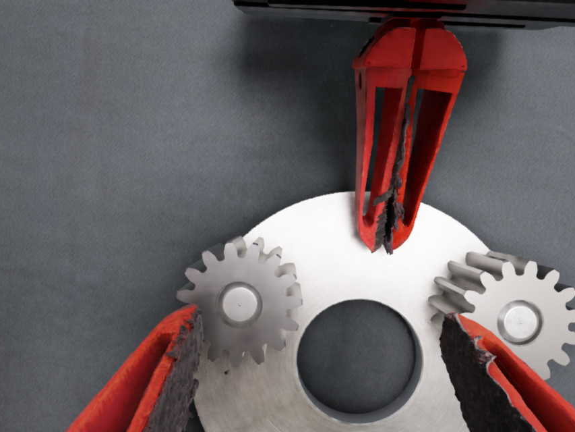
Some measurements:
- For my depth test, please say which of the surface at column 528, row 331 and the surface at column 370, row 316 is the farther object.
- The surface at column 370, row 316
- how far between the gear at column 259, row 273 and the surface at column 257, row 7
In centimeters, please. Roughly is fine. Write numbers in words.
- Eight centimetres
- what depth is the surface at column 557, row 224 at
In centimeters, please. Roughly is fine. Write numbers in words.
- Sixteen centimetres
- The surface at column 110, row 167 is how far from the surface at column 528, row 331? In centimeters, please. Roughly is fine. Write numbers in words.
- Seventeen centimetres
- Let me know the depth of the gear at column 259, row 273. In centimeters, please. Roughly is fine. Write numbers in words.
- Twelve centimetres
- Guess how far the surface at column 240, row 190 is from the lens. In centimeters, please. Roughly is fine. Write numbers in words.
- Sixteen centimetres
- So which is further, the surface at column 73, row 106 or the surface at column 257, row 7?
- The surface at column 73, row 106
